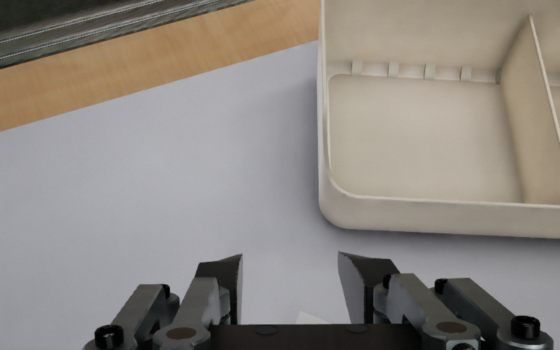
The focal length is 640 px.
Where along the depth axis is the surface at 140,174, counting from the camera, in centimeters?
I'd say 40.1 cm.
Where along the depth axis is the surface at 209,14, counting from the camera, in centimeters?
I'd say 50.5 cm.
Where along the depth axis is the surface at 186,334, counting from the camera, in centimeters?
I'd say 12.2 cm.
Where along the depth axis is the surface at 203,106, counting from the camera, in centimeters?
I'd say 43.3 cm.
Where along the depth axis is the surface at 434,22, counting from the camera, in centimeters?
I'd say 42.2 cm.
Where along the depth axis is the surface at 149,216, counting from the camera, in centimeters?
I'd say 38.6 cm.
